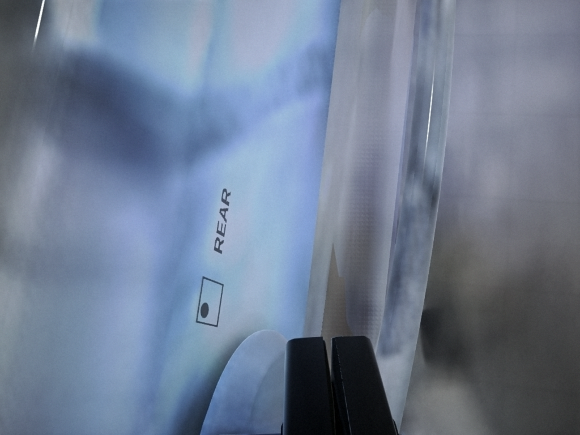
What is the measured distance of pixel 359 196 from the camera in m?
0.385

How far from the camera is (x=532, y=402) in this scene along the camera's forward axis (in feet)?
2.936

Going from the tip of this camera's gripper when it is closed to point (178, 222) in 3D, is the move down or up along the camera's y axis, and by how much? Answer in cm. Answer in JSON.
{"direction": "up", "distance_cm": 2.9}

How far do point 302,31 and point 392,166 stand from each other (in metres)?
0.457

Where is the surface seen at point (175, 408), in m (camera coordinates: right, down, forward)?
(-0.023, 0.039, 0.117)

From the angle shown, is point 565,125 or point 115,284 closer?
point 115,284

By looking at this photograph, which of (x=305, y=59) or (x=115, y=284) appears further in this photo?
(x=305, y=59)

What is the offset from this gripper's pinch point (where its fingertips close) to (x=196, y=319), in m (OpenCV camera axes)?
(-0.026, -0.008, 0.021)

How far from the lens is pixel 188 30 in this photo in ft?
0.382

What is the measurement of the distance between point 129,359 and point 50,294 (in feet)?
0.070

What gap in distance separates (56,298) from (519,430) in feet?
3.108

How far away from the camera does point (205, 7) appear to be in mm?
121

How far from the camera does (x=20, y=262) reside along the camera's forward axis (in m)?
0.086

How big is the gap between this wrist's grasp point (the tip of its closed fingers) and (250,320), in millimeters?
51

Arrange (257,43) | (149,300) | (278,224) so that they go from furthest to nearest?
(278,224), (257,43), (149,300)

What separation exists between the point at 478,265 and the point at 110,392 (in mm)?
924

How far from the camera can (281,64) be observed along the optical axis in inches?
6.35

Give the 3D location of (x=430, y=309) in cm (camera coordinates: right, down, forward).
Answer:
(23.5, 15.4, 95.4)

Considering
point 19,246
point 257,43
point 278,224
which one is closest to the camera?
point 19,246

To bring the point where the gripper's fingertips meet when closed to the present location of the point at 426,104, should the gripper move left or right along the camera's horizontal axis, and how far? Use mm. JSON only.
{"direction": "right", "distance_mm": 51}

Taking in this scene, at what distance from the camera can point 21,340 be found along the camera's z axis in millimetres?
86

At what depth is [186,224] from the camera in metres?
0.117

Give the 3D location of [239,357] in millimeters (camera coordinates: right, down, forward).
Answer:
(-11, 31, 127)

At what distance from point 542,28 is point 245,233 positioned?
1.048 m

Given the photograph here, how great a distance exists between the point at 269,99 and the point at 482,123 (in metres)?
0.926

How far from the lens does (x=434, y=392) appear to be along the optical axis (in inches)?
36.44

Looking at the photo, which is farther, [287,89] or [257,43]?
[287,89]
